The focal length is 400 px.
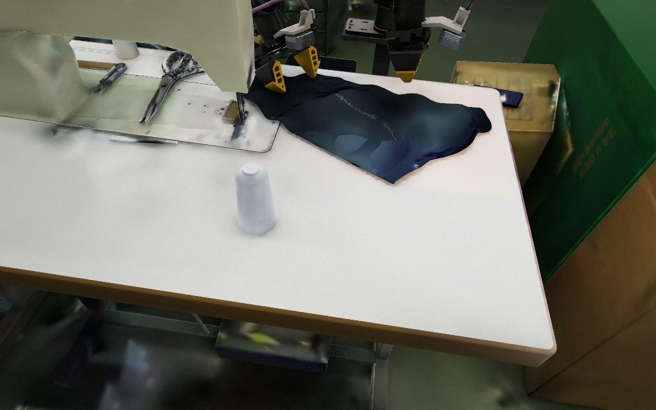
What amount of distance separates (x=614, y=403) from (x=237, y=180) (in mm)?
1284

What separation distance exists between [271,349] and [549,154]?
1.062 meters

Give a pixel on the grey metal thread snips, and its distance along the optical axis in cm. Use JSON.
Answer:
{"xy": [112, 75], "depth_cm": 82.6}

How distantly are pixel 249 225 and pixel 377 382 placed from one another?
0.811 m

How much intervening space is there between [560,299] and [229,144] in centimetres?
97.7

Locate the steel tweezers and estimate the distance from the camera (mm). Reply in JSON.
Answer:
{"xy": [116, 138], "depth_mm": 706}

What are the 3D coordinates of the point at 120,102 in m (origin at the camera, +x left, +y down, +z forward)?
(0.408, -0.202, 0.785)

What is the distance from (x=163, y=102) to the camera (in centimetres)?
79.1

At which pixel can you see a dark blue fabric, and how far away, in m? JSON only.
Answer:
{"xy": [371, 112], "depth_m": 0.786}

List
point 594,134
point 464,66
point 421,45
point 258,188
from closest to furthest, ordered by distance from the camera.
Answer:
point 258,188
point 421,45
point 594,134
point 464,66

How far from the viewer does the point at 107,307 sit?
1282 millimetres

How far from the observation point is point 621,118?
950mm

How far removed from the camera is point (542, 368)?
1.144 m

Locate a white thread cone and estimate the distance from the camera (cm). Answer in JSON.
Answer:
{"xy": [261, 221], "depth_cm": 57.1}

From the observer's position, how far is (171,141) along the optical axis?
2.322 feet

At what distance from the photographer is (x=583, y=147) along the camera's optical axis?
43.11 inches

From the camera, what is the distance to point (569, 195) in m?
1.132

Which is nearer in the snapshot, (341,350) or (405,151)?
(405,151)

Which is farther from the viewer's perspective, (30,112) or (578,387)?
(578,387)

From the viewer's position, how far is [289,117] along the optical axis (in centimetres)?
75.9

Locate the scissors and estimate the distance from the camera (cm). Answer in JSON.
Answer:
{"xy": [172, 73], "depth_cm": 83.9}

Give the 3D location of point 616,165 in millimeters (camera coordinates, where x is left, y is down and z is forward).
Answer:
(-679, -93, 942)
